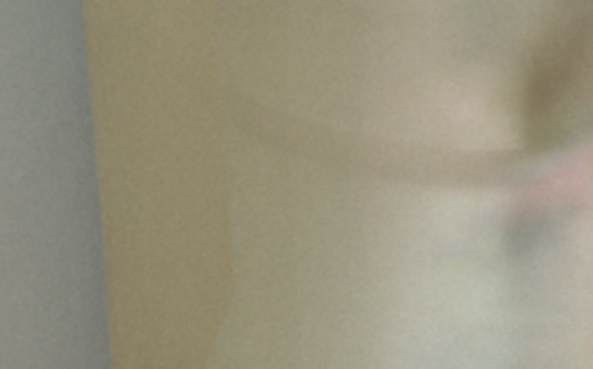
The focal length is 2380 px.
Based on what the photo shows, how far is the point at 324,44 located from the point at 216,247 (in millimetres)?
31

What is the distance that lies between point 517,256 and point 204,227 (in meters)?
0.03

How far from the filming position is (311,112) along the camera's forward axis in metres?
0.20

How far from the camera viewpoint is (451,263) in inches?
8.33

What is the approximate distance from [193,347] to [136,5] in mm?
39

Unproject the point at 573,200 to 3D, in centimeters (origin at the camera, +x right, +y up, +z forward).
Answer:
(2.4, -0.1, 20.9)

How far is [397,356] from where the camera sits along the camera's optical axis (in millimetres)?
219

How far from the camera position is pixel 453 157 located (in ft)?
0.66

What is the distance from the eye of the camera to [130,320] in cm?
24.2

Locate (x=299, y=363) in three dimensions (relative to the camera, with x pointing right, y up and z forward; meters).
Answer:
(0.000, -0.017, 0.223)

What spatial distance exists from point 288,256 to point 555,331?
1.00 inches

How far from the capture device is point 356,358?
0.22 meters

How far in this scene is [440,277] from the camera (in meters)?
0.21

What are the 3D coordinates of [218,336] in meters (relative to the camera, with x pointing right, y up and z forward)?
(-0.007, -0.014, 0.227)

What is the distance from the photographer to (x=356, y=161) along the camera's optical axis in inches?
8.07

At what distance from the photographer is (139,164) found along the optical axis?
0.737ft
